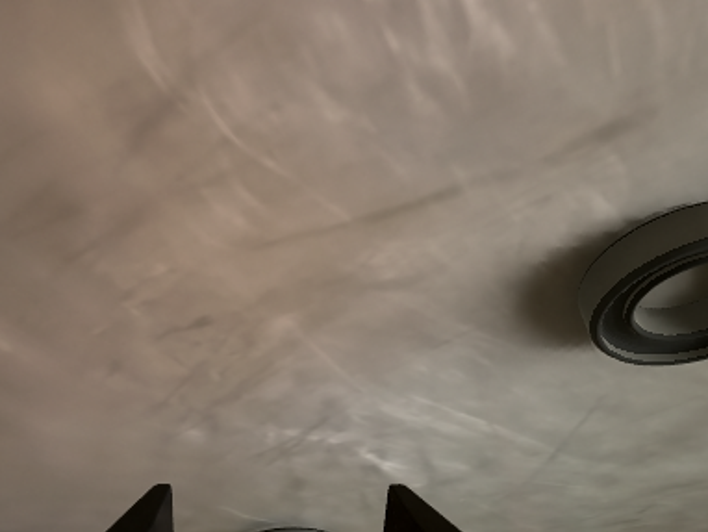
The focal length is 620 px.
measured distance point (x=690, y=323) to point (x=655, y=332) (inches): 0.6
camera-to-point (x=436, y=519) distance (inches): 3.8
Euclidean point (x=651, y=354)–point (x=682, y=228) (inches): 2.6
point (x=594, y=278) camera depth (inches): 8.8
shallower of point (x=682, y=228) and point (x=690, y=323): point (x=682, y=228)
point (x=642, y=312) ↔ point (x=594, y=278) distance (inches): 1.5
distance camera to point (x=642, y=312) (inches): 9.7
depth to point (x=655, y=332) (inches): 9.5
